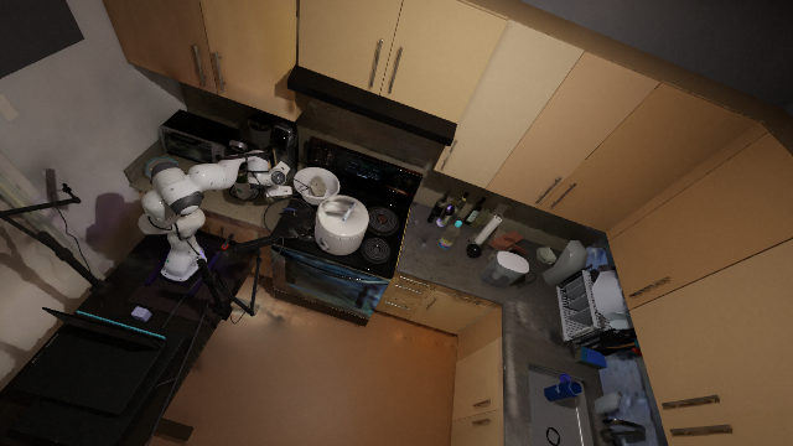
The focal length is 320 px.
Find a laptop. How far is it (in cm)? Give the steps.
Location: (105, 351)
Edge pixels: (79, 404), (102, 323)
Span in pixels = sqrt((102 - 79)^2 + (404 - 323)^2) = 84 px
Real span ≈ 31.6 cm
Depth = focal length * real span / span in pixels = 320 * 31.6 / 84 = 120.4 cm
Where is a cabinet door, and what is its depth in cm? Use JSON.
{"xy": [519, 53], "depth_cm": 120.4}
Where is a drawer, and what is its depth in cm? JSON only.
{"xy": [410, 292], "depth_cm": 222.7}
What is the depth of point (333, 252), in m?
1.802
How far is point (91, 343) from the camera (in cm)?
133.3
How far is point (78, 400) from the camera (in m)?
1.222
